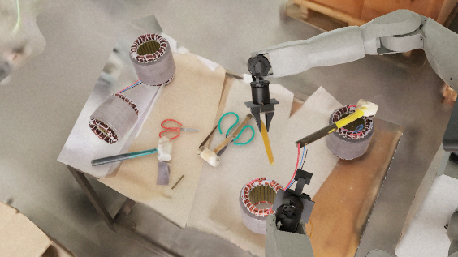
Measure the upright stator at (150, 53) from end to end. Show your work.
True span ~ 21.7 cm
Edges: (142, 34), (163, 85)
Span in the image = sqrt((163 - 142)**2 + (85 - 34)**2) = 55 px
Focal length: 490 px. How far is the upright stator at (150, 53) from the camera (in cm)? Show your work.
Distance from the camera = focal length * true span / span in the image = 490 * 21.7 / 55 = 193.3 cm
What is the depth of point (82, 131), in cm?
190.0
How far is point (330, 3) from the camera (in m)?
2.944
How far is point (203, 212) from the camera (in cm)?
163.3
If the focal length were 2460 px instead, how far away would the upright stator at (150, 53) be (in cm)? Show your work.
Distance from the camera = focal length * true span / span in the image = 2460 * 21.7 / 55 = 970.6 cm
